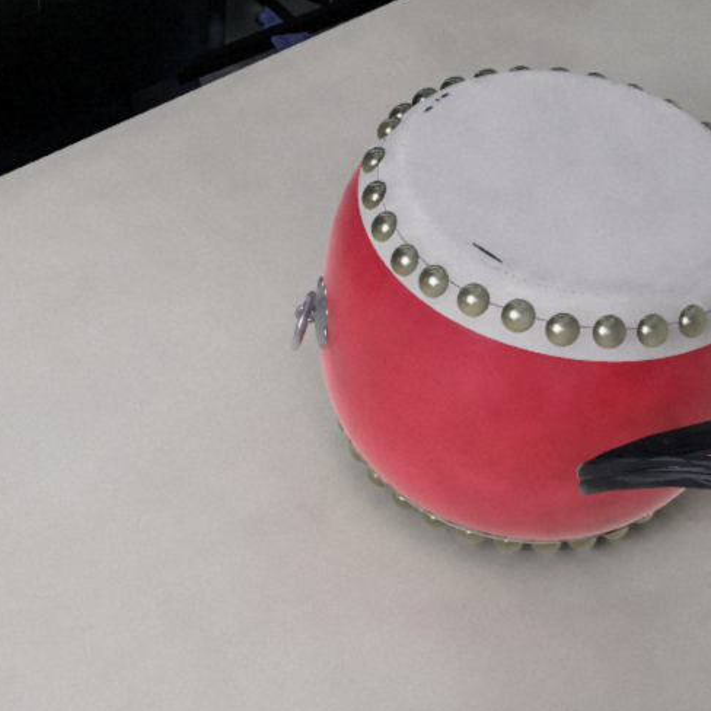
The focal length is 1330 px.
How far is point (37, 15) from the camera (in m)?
0.592
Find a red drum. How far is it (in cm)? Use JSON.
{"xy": [583, 244], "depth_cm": 35.8}
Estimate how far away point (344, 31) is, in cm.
61.5
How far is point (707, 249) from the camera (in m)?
0.361
